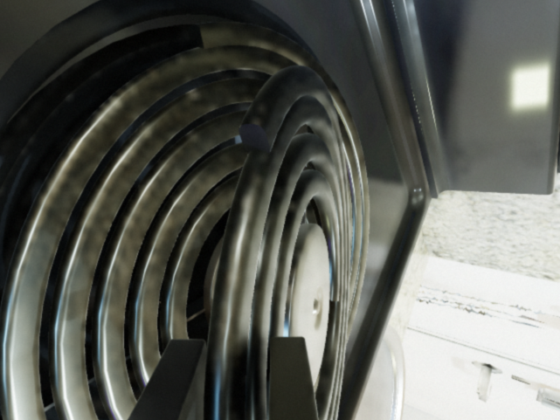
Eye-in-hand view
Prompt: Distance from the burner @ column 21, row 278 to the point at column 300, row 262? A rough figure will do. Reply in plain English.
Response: approx 7 cm

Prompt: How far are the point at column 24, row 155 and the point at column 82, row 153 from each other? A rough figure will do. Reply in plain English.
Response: I get 2 cm.

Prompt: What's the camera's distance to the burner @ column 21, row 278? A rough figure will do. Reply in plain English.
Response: 9 cm.

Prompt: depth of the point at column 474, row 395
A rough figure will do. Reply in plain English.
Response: 120 cm, roughly.

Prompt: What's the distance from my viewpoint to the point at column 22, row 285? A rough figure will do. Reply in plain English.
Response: The camera is 9 cm from the point at column 22, row 285.

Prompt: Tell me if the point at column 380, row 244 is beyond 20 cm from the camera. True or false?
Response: true

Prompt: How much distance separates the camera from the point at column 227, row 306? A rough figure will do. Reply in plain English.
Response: Somewhere near 7 cm.

